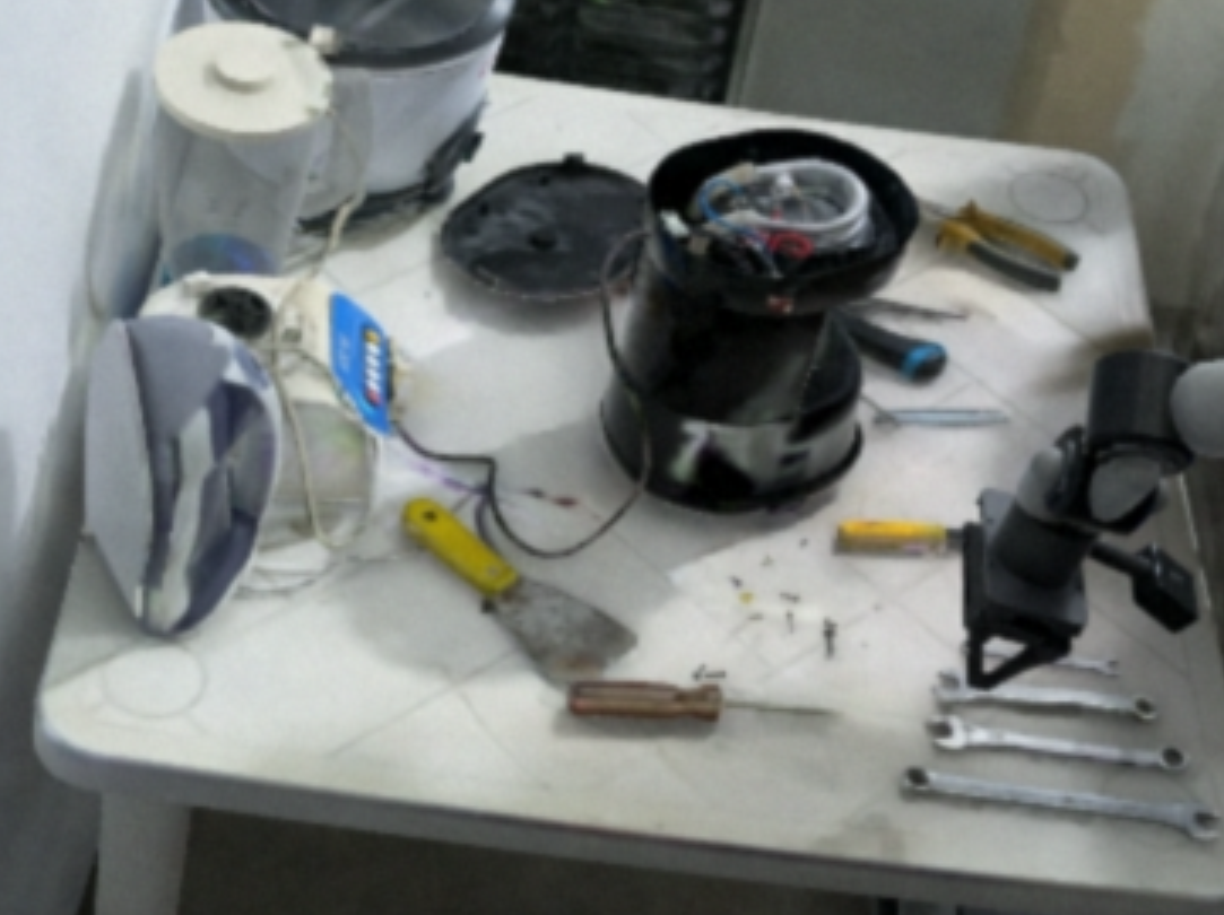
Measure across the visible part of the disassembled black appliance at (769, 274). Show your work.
Real size ≈ 28.7 cm
Opposite edges: (727, 514), (795, 129)
Size in the image = √((795 - 727)² + (514 - 129)²) = 391 px
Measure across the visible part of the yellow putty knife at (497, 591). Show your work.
Real size ≈ 18.2 cm
Opposite edges: (403, 530), (610, 665)
Size in the image = √((610 - 403)² + (665 - 530)²) = 247 px
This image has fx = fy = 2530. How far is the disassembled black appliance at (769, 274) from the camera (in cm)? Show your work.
Distance = focal length × real size / size in the image = 2530 × 28.7 / 391 = 185.7 cm
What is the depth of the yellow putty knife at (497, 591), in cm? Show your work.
Distance = focal length × real size / size in the image = 2530 × 18.2 / 247 = 186.4 cm
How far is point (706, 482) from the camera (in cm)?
183.9
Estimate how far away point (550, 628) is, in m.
1.75
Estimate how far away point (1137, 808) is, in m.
1.69
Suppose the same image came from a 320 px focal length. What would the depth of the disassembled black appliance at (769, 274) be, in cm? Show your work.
Distance = focal length × real size / size in the image = 320 × 28.7 / 391 = 23.5 cm
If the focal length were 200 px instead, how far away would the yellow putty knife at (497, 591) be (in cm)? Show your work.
Distance = focal length × real size / size in the image = 200 × 18.2 / 247 = 14.7 cm
